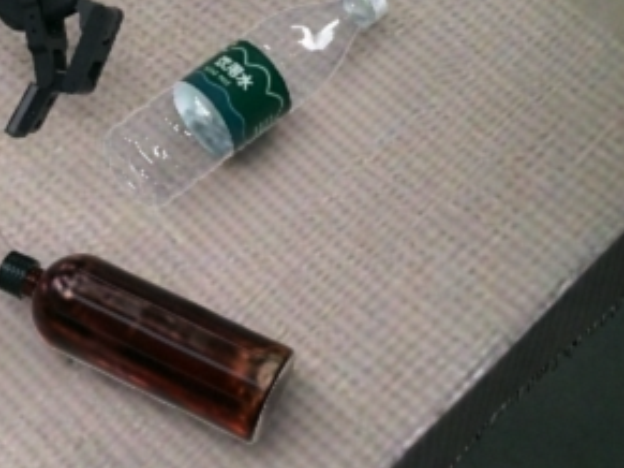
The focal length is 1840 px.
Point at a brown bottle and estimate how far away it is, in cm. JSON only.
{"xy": [82, 301], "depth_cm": 113.6}
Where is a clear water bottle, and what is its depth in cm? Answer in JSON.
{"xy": [151, 166], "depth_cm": 119.3}
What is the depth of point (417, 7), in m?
1.329
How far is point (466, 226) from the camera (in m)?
1.236
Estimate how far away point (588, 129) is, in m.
1.273
